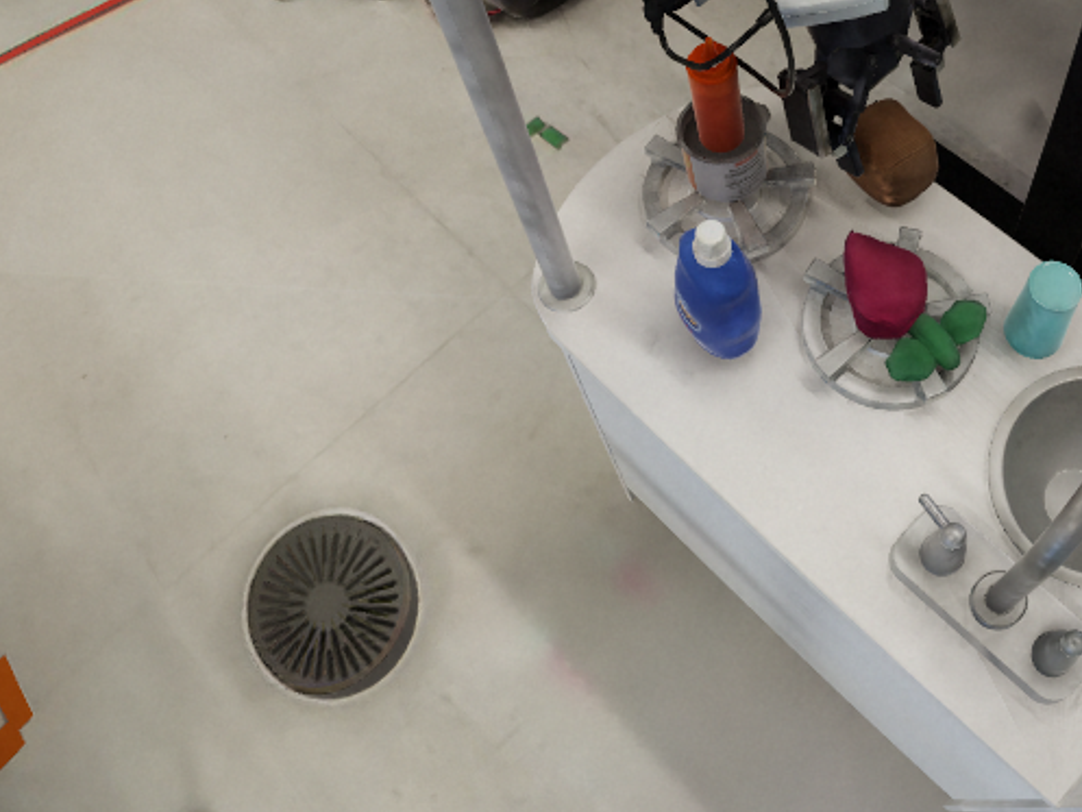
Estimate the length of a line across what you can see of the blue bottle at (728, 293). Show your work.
Real span ≈ 5.8 cm
Edges: (673, 293), (759, 293)
Span in the image = 759 − 673 = 86 px
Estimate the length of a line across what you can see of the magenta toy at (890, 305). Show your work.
Real span ≈ 10.4 cm
Edges: (842, 269), (962, 360)
Span in the image = √((962 − 842)² + (360 − 269)²) = 151 px
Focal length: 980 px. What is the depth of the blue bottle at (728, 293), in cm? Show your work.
Distance from the camera = focal length × real span / span in the image = 980 × 5.8 / 86 = 66.1 cm
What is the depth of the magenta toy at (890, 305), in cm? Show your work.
Distance from the camera = focal length × real span / span in the image = 980 × 10.4 / 151 = 67.5 cm
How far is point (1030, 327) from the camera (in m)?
0.638
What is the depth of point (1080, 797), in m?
0.491
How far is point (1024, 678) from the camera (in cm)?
54.7
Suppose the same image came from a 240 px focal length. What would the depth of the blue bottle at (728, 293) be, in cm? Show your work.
Distance from the camera = focal length × real span / span in the image = 240 × 5.8 / 86 = 16.2 cm
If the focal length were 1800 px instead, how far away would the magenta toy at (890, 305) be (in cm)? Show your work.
Distance from the camera = focal length × real span / span in the image = 1800 × 10.4 / 151 = 124.0 cm
